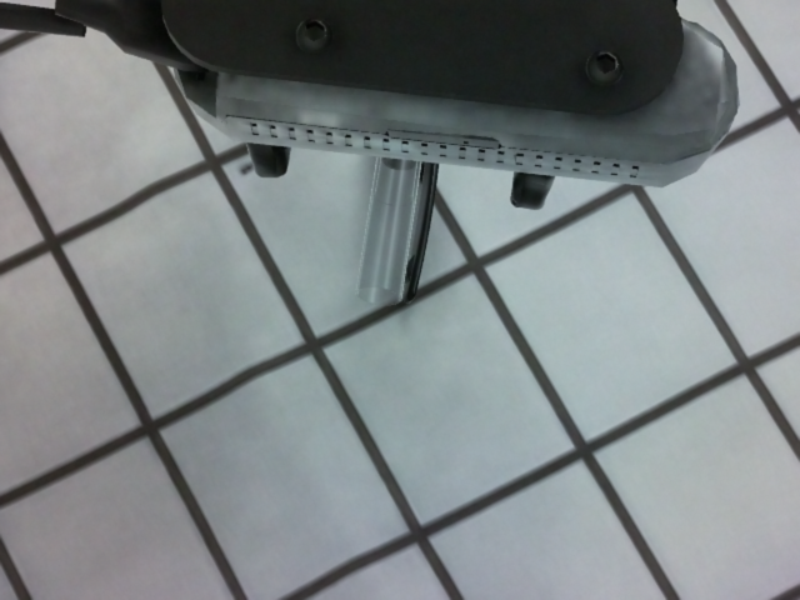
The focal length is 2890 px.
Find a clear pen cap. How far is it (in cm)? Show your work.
Location: (385, 259)
Edge pixels: (366, 227), (428, 237)
Size in the image = √((428 - 366)² + (237 - 227)²) = 63 px
Physical size ≈ 1.3 cm
Distance = focal length × physical size / size in the image = 2890 × 1.3 / 63 = 59.6 cm
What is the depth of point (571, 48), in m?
0.446
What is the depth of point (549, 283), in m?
0.614
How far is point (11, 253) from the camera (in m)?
0.616
